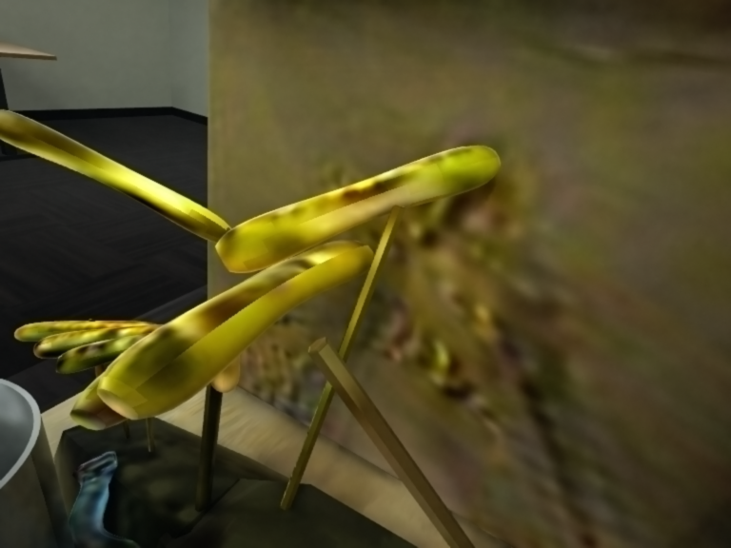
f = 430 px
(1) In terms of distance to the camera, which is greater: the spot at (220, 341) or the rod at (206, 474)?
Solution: The rod at (206, 474).
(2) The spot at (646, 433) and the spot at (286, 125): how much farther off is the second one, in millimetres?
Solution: 43 mm.
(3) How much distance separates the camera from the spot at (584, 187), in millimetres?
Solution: 199 mm.
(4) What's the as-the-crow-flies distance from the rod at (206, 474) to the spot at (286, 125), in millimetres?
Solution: 201 mm.
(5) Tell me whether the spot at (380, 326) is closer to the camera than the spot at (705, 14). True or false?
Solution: False.
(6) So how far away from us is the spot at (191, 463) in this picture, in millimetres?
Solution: 265 mm.
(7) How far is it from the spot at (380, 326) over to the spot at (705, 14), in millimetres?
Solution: 215 mm.
